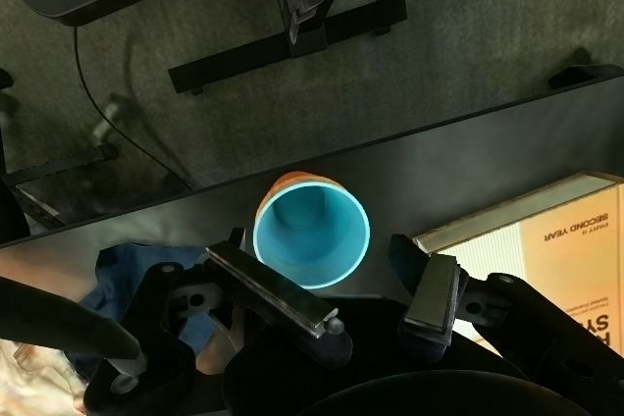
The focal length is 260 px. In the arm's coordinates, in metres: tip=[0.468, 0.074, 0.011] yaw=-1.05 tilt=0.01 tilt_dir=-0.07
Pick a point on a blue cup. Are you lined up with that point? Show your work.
Blue cup: at (294, 245)
Spot straight below the gripper: (300, 200)
Error right in the picture ~ -0.006 m
Error up in the picture ~ -0.033 m
Picture right, in the arm's axes = (cos(yaw), sin(yaw)) = (cos(-1.05), sin(-1.05)) = (0.498, -0.867)
Picture up, in the arm's axes = (-sin(yaw), cos(yaw)) = (0.867, 0.498)
Move = error right * picture right + error up * picture up = -0.006 * (0.498, -0.867) + (-0.033) * (0.867, 0.498) = (-0.032, -0.011) m
Goal = tip + move = (0.468, 0.074) + (-0.032, -0.011) = (0.436, 0.063) m
Distance to move = sqrt((-0.032)**2 + (-0.011)**2) = 0.034 m
Lined up (within 0.02 m)? 0.034 >= 0.02, so no
